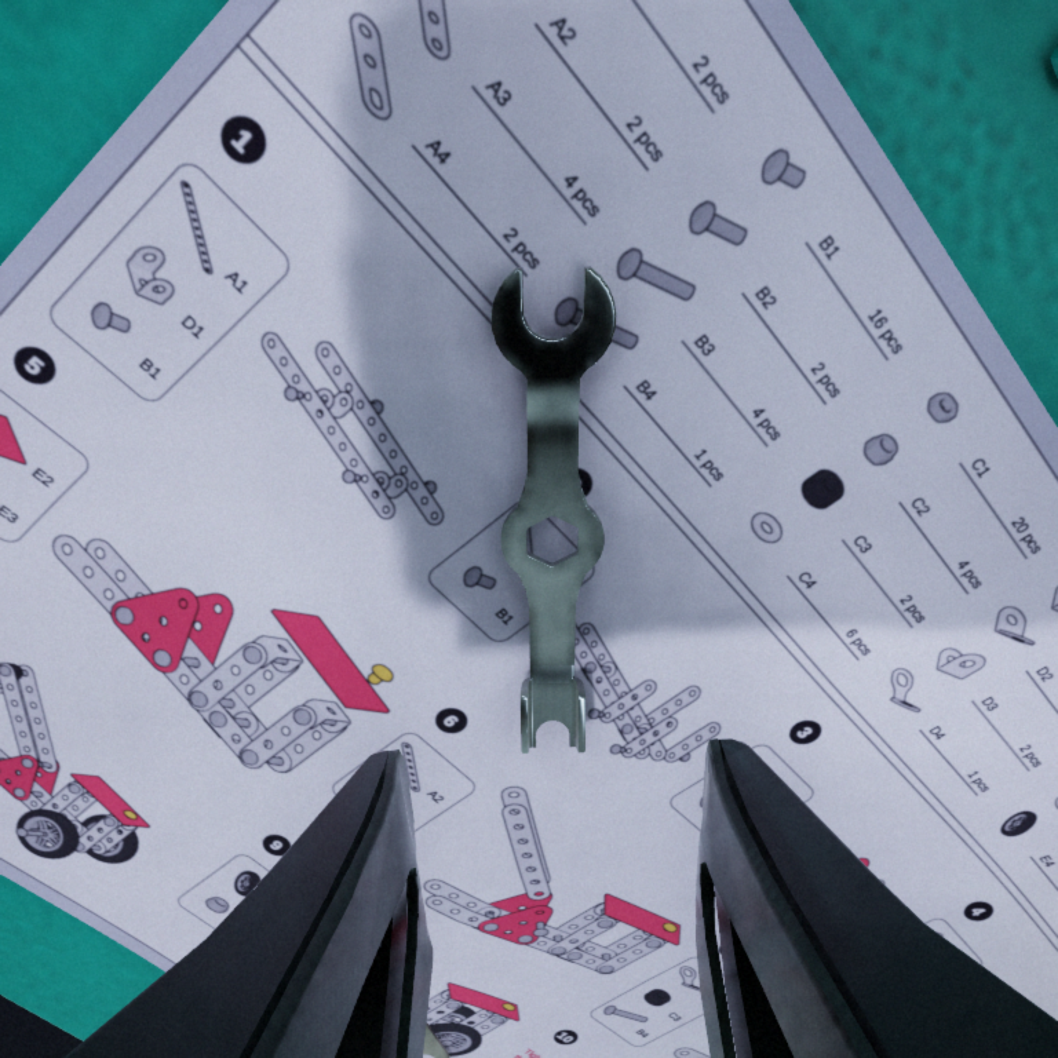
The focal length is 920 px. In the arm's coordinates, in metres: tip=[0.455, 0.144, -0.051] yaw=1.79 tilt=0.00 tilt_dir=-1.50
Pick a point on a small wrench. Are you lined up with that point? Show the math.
Small wrench: pixel (557, 409)
Spot straight below the gripper: (544, 623)
Gap right in the image ≈ 0.003 m
Gap up in the image ≈ 0.032 m
Image right, in the arm's axes = (cos(yaw), sin(yaw)) = (cos(1.79), sin(1.79)) = (-0.217, 0.976)
Image up, in the arm's axes = (-sin(yaw), cos(yaw)) = (-0.976, -0.217)
Move = gap right × image right + gap up × image up = 0.003 × (-0.217, 0.976) + 0.032 × (-0.976, -0.217) = (-0.032, -0.004) m
New position = tip + move = (0.455, 0.144) + (-0.032, -0.004) = (0.423, 0.140) m
Distance to move = √((-0.032)² + (-0.004)²) = 0.032 m
Lined up (within 0.02 m)? 0.032 ≥ 0.02, so no
